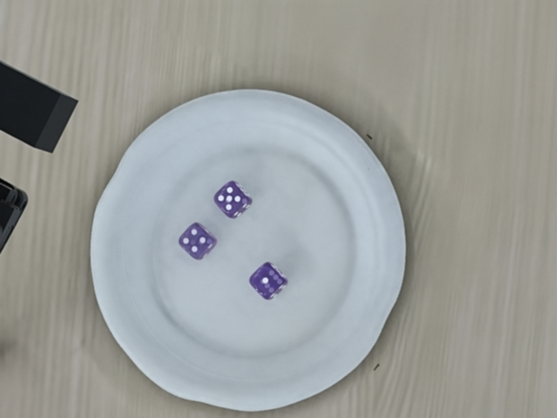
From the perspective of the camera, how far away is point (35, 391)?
1143 millimetres

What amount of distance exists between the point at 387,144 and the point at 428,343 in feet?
0.327

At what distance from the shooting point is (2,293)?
1150 millimetres

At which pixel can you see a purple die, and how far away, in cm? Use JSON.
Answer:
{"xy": [236, 205], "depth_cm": 111.1}

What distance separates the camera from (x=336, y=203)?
111.5 cm

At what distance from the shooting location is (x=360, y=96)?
1.117 metres

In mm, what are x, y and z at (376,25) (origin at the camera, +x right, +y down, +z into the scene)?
(49, -91, 1118)

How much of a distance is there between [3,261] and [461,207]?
0.236 meters

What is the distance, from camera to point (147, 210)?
1.130m

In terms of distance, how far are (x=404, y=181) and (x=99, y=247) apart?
15.5 cm

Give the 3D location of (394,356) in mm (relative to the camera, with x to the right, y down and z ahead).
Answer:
(57, 72, 1105)

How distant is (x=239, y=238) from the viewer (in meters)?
1.124

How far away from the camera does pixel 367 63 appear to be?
111.8cm

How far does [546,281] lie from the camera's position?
1092 millimetres

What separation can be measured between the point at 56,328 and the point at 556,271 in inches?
9.98
